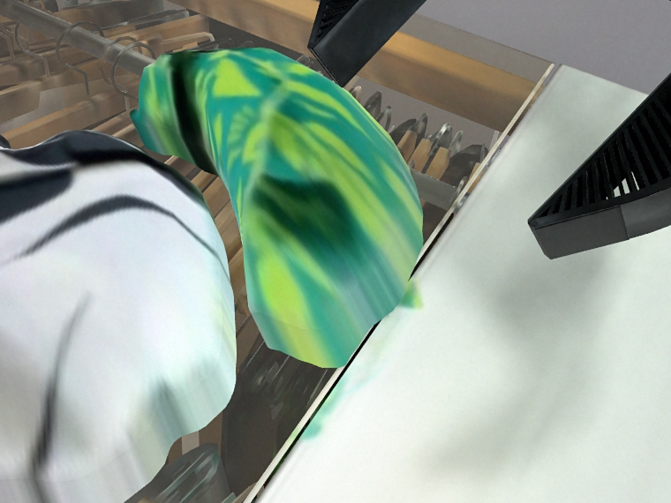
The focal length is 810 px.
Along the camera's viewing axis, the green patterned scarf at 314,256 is 38.9 cm out.
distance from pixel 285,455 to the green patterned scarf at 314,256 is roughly 21.2 cm
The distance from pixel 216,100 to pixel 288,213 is 9.1 cm.
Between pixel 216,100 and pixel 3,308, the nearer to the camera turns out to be pixel 3,308.
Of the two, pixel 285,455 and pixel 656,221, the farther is pixel 285,455.
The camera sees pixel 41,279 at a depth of 35.2 cm.
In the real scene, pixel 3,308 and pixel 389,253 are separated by 18.4 cm, point to point.
